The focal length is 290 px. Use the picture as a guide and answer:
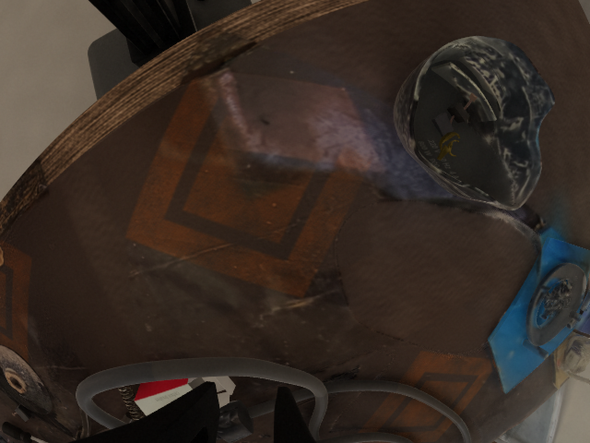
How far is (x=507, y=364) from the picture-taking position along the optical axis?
20.8 cm

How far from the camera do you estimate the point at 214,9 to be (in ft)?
1.88

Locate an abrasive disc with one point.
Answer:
(28, 392)

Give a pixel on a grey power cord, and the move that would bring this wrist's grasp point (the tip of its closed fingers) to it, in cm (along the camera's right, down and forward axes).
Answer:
(303, 380), offset (1.9, 2.7, 5.7)

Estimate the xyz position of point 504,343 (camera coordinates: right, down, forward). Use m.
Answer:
(0.192, 0.112, 0.201)

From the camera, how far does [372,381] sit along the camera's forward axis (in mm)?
186

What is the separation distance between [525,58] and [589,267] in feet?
0.89

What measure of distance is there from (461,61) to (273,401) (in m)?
0.26

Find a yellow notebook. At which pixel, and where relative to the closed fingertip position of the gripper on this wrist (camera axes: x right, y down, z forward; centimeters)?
(560, 380), offset (38.5, 16.6, 16.0)

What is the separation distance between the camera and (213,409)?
0.07 meters

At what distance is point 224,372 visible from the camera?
0.345 feet

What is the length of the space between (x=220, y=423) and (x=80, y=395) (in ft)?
0.32

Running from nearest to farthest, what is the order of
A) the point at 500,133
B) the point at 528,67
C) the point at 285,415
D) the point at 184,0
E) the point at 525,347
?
the point at 285,415
the point at 528,67
the point at 500,133
the point at 525,347
the point at 184,0

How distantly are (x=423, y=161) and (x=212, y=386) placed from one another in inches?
4.53

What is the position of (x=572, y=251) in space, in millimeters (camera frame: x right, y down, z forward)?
(279, 30, 197)

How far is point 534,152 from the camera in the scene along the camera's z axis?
126mm

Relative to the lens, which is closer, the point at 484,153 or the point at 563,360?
the point at 484,153

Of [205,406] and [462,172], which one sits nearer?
[205,406]

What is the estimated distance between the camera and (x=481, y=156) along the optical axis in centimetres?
15.8

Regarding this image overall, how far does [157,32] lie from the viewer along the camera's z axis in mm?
455
